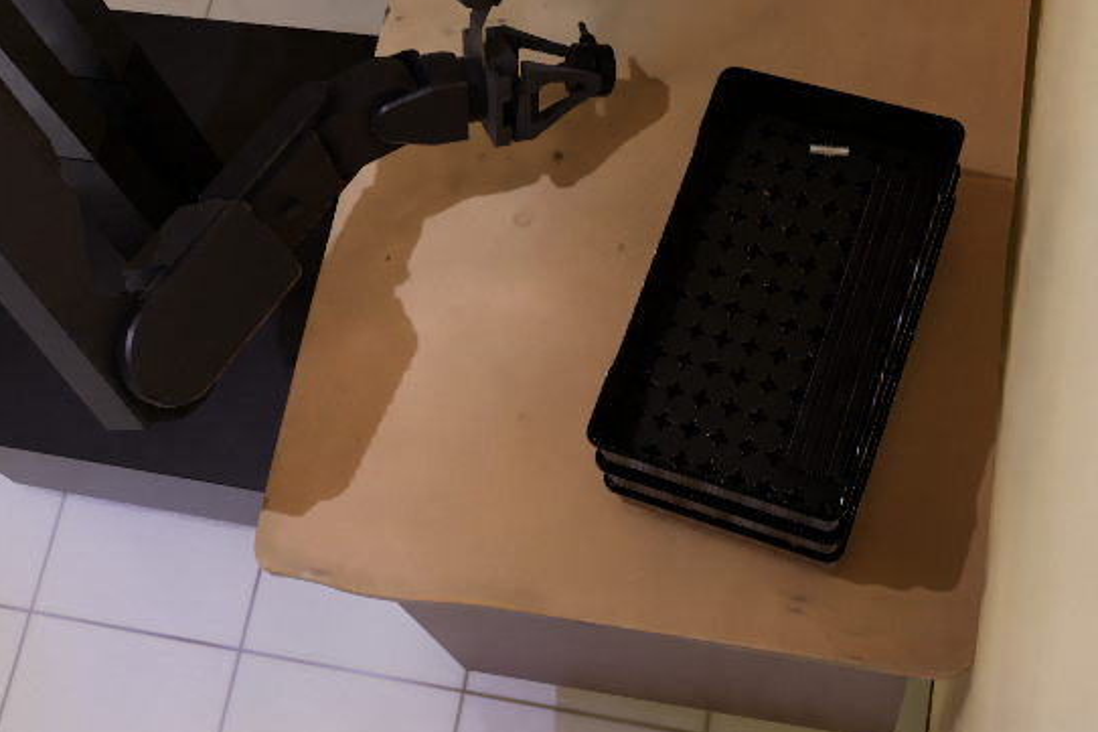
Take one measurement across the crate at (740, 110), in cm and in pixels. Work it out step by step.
Real size ≈ 19.4 cm
Opposite edges: (656, 248), (905, 331)
Size in the image = sqrt((905 - 656)^2 + (331 - 248)^2) = 262 px
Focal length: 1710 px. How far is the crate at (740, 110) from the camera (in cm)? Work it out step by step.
Depth = focal length * real size / size in the image = 1710 * 19.4 / 262 = 126.6 cm
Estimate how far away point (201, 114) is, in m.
2.183
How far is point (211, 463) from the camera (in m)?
1.990
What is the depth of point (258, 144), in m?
1.381
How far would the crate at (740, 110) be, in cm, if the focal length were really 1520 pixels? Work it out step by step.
Depth = focal length * real size / size in the image = 1520 * 19.4 / 262 = 112.5 cm
